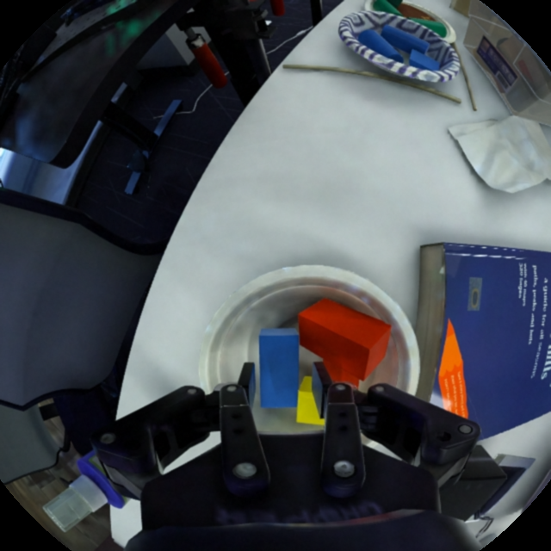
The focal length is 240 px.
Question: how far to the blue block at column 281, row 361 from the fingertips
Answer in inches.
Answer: 0.8

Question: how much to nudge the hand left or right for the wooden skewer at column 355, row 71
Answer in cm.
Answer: 8.5 right

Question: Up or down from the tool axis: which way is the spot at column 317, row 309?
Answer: up

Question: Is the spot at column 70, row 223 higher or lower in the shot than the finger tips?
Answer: higher

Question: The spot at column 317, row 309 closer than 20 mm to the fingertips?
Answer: no

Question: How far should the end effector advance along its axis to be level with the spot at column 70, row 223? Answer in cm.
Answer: 4.4

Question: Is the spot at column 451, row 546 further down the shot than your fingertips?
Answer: yes

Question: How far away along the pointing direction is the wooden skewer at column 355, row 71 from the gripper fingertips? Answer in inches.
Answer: 1.7

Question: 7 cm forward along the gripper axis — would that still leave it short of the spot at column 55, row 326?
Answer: yes

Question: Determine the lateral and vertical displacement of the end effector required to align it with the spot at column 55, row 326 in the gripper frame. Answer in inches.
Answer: 16.3 left, 1.2 down

